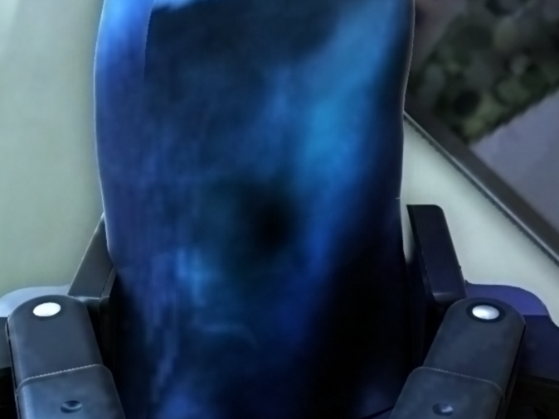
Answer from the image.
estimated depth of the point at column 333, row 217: 5.8 inches
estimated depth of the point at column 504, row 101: 7.6 inches
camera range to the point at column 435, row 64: 7.6 inches
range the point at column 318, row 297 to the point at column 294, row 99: 1.3 inches
